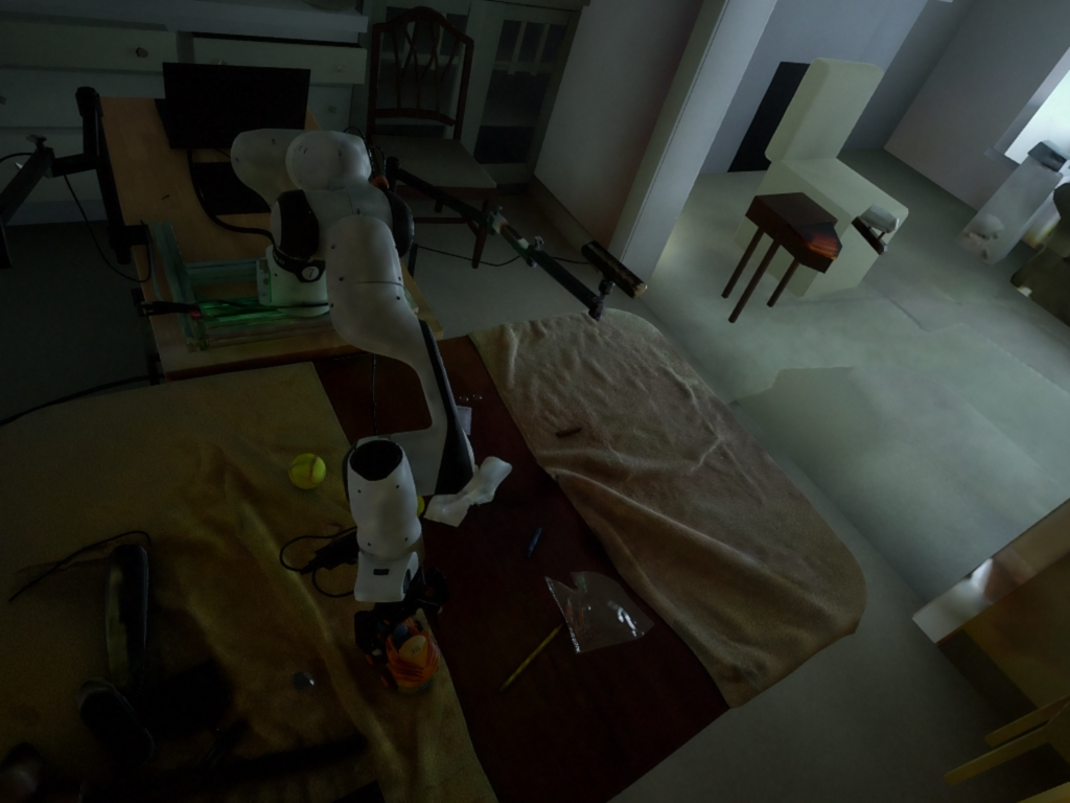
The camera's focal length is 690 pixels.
Q1. What's nearer the camera in this picture, the beige towel or the black screen?
A1. the beige towel

Q2. Tell me how long the beige towel is, end to end. Round it.
A2. approx. 1.0 m

Q3. What distance separates the white napkin from the camera? Round it.
A3. approx. 1.3 m

